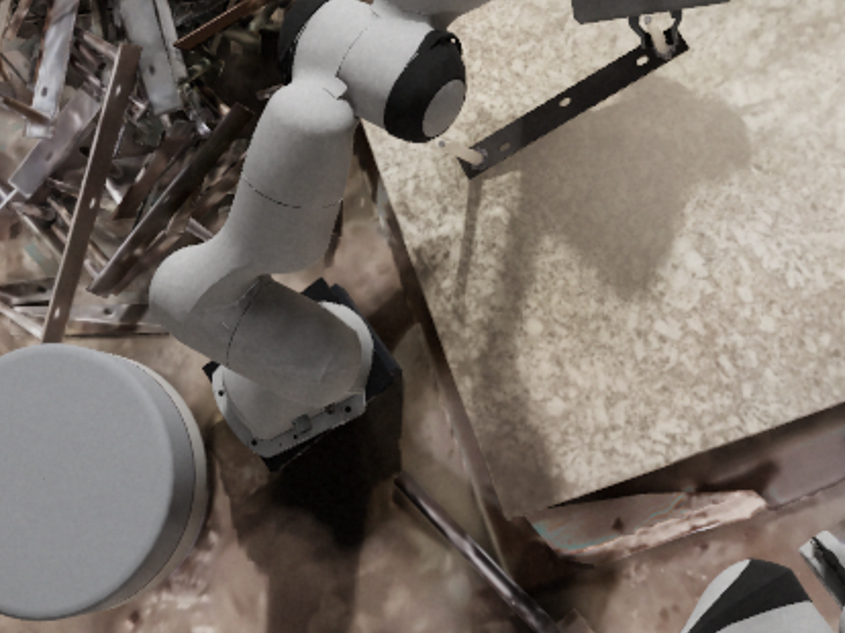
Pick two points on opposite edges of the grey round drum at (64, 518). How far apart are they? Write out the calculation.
Physical span ≈ 34.3 cm
Endpoints: (64, 343), (64, 618)
Span in pixels = 618 - 343 = 275 px
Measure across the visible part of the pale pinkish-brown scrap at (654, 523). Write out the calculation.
Physical span ≈ 28.0 cm
Endpoints: (545, 540), (767, 507)
Span in pixels = √((767 - 545)² + (540 - 507)²) = 224 px
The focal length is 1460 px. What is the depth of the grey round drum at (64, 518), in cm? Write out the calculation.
Distance from the camera = focal length × physical span / span in pixels = 1460 × 34.3 / 275 = 182.1 cm
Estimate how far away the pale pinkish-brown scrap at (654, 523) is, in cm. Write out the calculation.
Distance from the camera = focal length × physical span / span in pixels = 1460 × 28.0 / 224 = 182.5 cm
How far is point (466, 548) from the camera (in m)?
1.883
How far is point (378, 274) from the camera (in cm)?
203.0
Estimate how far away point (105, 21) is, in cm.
205.8
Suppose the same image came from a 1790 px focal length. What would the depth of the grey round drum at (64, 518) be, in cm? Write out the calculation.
Distance from the camera = focal length × physical span / span in pixels = 1790 × 34.3 / 275 = 223.3 cm
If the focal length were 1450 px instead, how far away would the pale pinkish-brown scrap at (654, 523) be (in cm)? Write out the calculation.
Distance from the camera = focal length × physical span / span in pixels = 1450 × 28.0 / 224 = 181.2 cm
